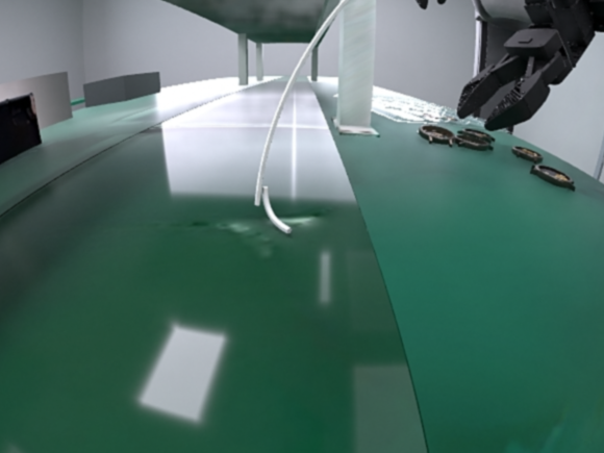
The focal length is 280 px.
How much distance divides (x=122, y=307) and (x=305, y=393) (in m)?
0.065

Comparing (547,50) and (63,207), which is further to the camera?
(547,50)

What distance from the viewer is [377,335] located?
78mm

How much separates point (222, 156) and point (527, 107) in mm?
303

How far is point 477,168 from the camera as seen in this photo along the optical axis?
0.214 m

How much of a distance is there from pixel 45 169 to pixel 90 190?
0.122 metres

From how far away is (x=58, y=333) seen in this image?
0.065m

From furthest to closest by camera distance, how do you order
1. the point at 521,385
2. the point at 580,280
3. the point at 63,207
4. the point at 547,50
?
the point at 547,50 → the point at 63,207 → the point at 580,280 → the point at 521,385

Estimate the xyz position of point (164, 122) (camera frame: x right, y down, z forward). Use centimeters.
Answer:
(-20.9, -15.4, 37.1)

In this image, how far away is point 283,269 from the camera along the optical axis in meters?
0.104

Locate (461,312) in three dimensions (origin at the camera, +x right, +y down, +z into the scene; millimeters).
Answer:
(53, 30, 82)

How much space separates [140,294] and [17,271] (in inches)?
2.96

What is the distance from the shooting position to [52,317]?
0.069 metres

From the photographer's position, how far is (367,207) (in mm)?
145

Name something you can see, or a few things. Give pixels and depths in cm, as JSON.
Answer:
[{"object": "metal ring", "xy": [445, 131], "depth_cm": 29.7}, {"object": "thin white strand", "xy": [259, 175], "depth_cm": 12.5}, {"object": "clear plastic tray", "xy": [410, 112], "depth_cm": 44.4}]

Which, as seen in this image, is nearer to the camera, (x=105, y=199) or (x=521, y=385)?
(x=521, y=385)

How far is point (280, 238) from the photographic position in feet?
0.397

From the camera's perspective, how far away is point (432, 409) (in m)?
0.055
